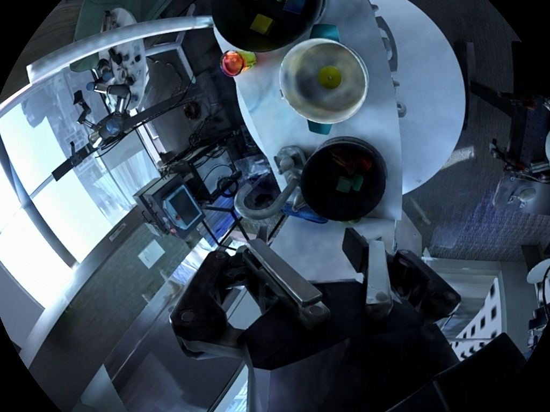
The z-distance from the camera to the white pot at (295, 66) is 27 cm.
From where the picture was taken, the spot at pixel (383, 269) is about 8 cm away.
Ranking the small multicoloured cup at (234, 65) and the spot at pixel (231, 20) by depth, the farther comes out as the small multicoloured cup at (234, 65).
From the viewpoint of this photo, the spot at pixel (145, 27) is 16 cm away.
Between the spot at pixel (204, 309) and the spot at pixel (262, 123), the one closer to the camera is the spot at pixel (204, 309).
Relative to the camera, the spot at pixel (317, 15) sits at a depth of 17 cm.
